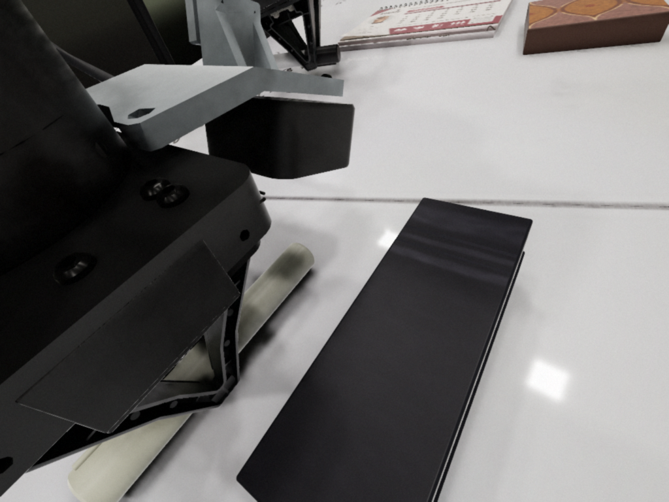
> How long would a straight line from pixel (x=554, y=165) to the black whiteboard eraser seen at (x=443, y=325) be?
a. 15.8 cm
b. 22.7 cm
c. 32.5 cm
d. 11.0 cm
a.
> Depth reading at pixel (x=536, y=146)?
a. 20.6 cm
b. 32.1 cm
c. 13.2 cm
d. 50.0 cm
a.
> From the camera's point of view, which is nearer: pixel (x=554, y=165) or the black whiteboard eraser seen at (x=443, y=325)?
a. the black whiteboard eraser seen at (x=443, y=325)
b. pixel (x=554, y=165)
a.
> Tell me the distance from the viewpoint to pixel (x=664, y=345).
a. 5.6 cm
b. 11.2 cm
b.
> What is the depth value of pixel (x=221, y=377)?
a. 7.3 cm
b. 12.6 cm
b.
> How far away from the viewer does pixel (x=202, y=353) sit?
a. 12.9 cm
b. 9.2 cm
a.
